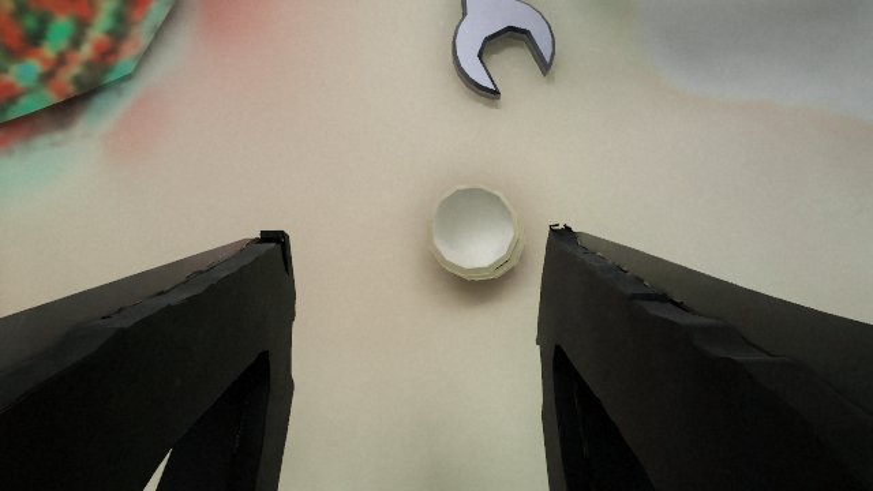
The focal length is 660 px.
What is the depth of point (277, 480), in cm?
6.8
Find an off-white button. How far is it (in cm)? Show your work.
Pixel: (467, 214)
Edge pixels: (467, 185), (476, 275)
Size in pixels = √((476 − 467)² + (275 − 185)²) = 90 px
Actual size ≈ 1.6 cm
Distance from the camera = focal length × actual size ÷ size in pixels = 660 × 1.6 ÷ 90 = 11.7 cm
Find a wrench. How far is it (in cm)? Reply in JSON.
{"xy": [497, 25], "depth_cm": 12.9}
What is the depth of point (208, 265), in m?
0.06
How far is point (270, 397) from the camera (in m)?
0.07
